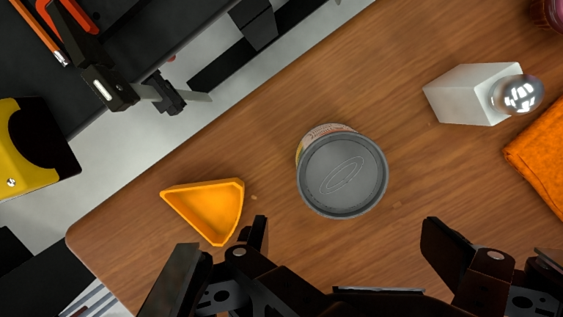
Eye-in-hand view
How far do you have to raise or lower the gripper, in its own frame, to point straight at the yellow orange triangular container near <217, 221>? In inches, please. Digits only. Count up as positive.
-1.5
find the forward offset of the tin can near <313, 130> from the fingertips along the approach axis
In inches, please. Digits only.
2.7
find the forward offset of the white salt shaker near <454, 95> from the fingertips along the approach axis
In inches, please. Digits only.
1.7
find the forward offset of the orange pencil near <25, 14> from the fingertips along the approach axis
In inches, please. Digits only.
3.5
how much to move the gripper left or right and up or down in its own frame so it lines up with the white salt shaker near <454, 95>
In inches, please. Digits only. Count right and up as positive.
[3.3, 3.0]
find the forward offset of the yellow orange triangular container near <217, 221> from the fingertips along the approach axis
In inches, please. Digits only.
3.1
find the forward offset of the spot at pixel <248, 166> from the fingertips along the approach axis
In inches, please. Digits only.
3.2
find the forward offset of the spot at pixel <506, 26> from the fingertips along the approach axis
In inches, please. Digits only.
3.3
